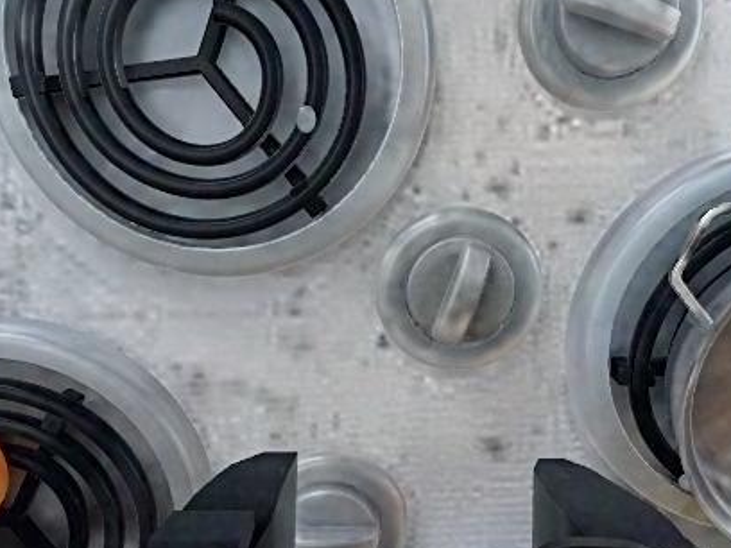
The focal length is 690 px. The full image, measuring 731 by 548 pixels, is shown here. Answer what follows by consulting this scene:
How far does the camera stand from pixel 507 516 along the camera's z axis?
245 millimetres

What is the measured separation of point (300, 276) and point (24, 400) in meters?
0.095

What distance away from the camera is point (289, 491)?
5.56 inches

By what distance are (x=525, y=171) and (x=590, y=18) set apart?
4.8 centimetres

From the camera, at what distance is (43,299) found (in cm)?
23.4

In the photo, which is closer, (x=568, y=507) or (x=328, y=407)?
(x=568, y=507)

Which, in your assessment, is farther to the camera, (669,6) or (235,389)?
(235,389)

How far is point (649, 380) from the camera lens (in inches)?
8.41

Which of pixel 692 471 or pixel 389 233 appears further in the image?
pixel 389 233

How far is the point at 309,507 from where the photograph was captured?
235 mm

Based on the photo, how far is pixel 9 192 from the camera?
8.94 inches

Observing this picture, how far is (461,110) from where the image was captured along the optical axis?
217 millimetres

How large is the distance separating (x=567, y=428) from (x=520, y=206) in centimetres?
8.0

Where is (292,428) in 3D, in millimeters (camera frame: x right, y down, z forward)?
(-25, 54, 241)

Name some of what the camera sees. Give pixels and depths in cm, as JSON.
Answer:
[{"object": "hob knob", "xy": [608, 22], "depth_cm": 19.7}]

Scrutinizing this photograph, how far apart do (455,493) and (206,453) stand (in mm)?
89

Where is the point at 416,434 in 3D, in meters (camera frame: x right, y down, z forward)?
(0.018, 0.056, 0.240)

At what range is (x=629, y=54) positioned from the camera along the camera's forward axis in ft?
0.659
